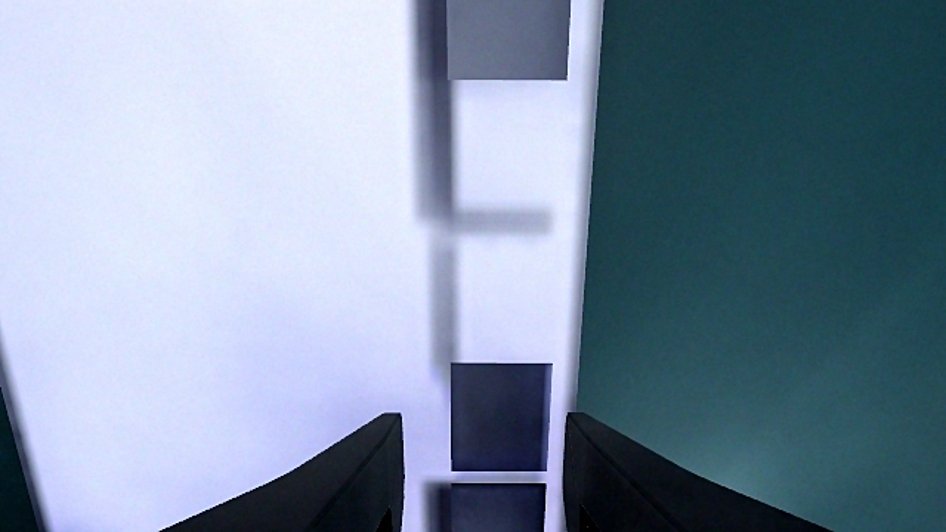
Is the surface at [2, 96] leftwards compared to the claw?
Yes
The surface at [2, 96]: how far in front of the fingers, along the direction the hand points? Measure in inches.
0.3 inches
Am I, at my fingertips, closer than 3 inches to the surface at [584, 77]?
Yes
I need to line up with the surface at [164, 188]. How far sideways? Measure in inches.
1.8 inches left
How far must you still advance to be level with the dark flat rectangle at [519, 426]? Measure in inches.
0.3 inches
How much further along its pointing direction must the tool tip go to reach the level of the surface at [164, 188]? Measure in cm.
0.7 centimetres
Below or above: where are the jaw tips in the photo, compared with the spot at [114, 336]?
Below
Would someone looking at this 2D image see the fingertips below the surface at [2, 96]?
Yes
